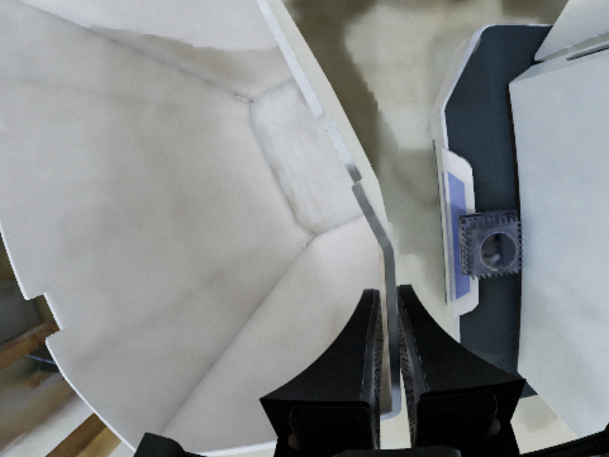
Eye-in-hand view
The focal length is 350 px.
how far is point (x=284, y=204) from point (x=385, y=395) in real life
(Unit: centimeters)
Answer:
About 46.5 centimeters.
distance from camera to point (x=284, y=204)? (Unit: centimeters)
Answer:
About 56.8 centimeters.
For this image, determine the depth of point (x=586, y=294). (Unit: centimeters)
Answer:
About 21.8 centimeters.
